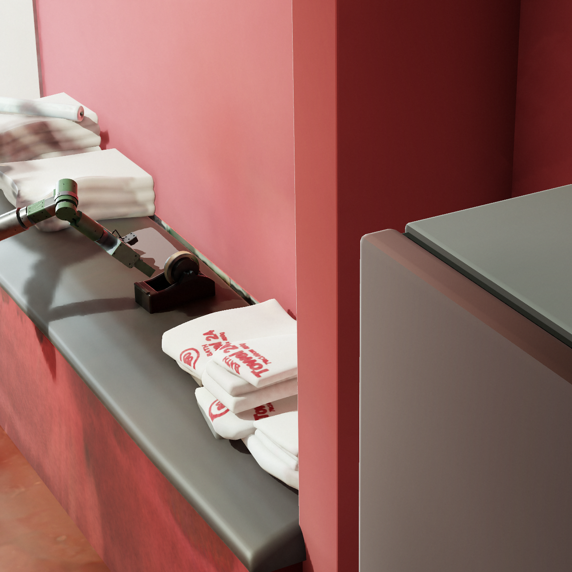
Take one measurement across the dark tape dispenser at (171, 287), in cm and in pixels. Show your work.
Actual size: about 19.9 cm
Opposite edges: (134, 299), (209, 277)
Size in pixels = sqrt((209 - 134)^2 + (299 - 277)^2) = 78 px
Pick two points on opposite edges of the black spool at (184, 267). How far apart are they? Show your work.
Actual size: about 7.1 cm
Opposite edges: (171, 273), (197, 263)
Size in pixels = sqrt((197 - 171)^2 + (273 - 263)^2) = 28 px
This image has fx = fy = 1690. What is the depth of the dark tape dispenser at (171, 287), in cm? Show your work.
Distance = focal length * actual size / size in pixels = 1690 * 19.9 / 78 = 431.2 cm
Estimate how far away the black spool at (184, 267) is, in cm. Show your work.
Distance = focal length * actual size / size in pixels = 1690 * 7.1 / 28 = 428.5 cm
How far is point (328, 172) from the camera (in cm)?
299.0
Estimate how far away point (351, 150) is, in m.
2.957
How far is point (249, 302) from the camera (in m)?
4.406
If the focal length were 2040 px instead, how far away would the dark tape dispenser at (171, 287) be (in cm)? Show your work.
Distance = focal length * actual size / size in pixels = 2040 * 19.9 / 78 = 520.5 cm
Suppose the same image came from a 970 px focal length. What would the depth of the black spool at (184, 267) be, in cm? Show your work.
Distance = focal length * actual size / size in pixels = 970 * 7.1 / 28 = 246.0 cm
